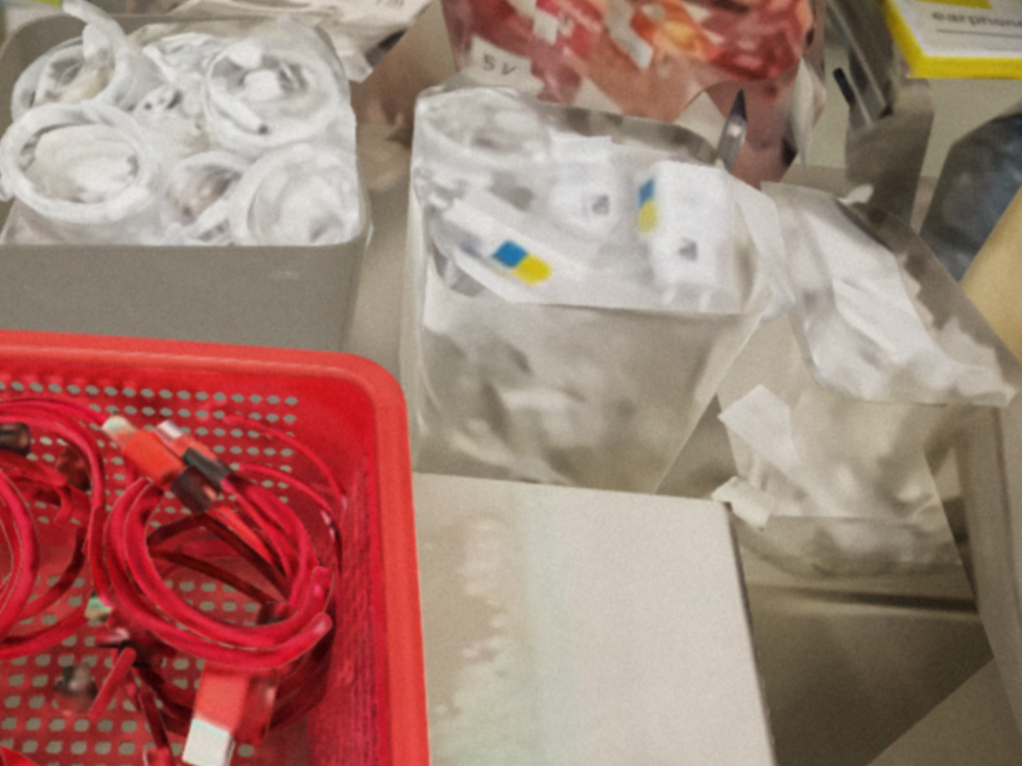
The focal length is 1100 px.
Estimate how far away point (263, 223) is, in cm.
39.0
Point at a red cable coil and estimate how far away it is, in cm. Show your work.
Location: (140, 446)
Endpoints: (121, 497), (318, 639)
Span in pixels = sqrt((318 - 121)^2 + (639 - 497)^2) = 243 px
Real span: about 6.1 cm
Depth = focal length * real span / span in pixels = 1100 * 6.1 / 243 = 27.6 cm
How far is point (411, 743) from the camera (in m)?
0.244
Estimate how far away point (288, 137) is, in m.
0.400
